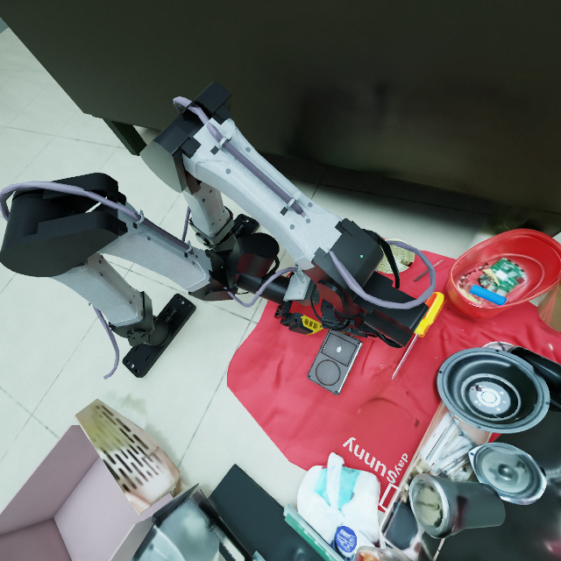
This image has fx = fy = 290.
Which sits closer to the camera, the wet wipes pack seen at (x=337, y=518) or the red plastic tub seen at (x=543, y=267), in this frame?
the wet wipes pack
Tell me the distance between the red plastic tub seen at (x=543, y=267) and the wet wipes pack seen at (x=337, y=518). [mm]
~567 mm
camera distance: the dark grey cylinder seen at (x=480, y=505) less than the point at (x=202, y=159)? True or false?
false
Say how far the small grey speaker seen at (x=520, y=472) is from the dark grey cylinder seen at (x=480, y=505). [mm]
~80 mm
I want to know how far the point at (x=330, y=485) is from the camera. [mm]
~469 mm
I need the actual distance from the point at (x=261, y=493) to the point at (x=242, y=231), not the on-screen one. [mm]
~547 mm
